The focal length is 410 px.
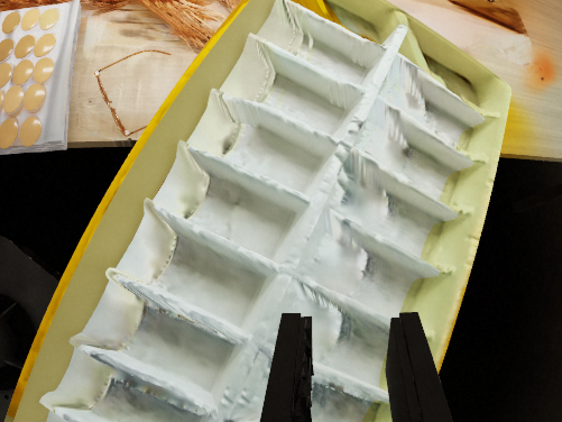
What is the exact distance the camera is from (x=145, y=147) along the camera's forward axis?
389 mm

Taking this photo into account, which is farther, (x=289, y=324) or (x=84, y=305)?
(x=84, y=305)

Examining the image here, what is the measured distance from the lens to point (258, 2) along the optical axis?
480 millimetres

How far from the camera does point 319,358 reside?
0.436 meters

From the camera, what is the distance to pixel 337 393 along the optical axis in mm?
432

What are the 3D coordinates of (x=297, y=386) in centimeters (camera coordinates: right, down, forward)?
(0.4, 4.9, 10.7)

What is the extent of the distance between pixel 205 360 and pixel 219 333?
3.4 centimetres

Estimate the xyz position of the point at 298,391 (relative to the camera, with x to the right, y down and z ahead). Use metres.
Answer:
(0.004, 0.049, 0.106)

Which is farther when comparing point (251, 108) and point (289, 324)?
point (251, 108)

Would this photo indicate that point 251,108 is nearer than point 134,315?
No

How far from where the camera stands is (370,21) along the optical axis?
532 millimetres

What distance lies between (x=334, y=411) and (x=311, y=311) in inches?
4.74

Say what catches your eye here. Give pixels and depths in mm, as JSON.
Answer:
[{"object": "white sheet", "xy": [58, 78], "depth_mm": 578}]

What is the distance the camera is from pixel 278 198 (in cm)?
44.7

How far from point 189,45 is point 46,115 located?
276mm

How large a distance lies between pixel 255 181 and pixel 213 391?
225 millimetres

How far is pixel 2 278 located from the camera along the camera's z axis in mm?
905

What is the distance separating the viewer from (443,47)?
0.515 m
